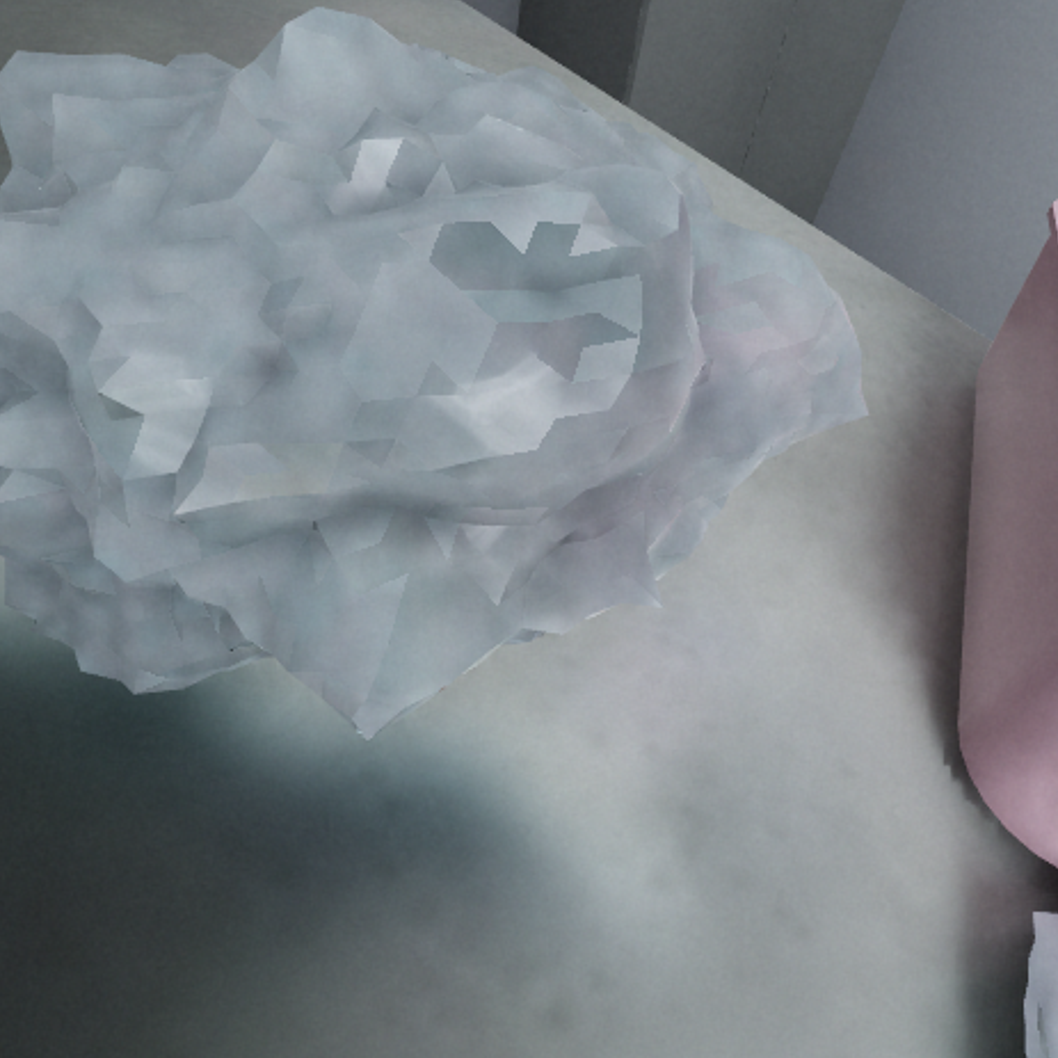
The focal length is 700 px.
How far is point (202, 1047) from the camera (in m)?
0.095
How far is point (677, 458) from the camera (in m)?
0.102
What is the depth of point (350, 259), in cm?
7.4
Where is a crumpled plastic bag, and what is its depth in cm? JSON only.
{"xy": [330, 254], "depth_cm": 7.4}
